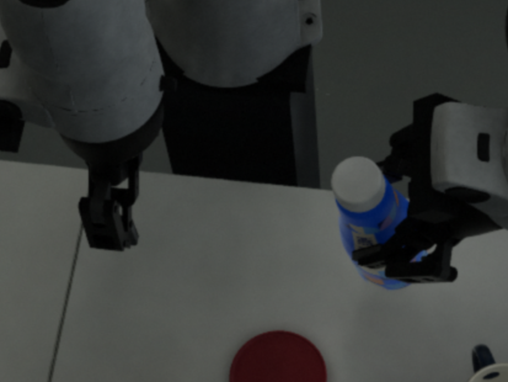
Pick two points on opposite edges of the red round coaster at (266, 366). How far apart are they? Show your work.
Actual size ≈ 9.0 cm
Edges: (228, 377), (326, 377)
Size in pixels = 326 − 228 = 98 px
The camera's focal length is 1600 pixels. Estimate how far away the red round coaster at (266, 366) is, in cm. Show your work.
Distance = focal length × actual size / size in pixels = 1600 × 9.0 / 98 = 146.9 cm
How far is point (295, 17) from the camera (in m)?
1.57
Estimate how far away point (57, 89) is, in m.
1.01
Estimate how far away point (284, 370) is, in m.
1.48
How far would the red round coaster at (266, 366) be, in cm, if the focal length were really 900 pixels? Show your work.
Distance = focal length × actual size / size in pixels = 900 × 9.0 / 98 = 82.7 cm
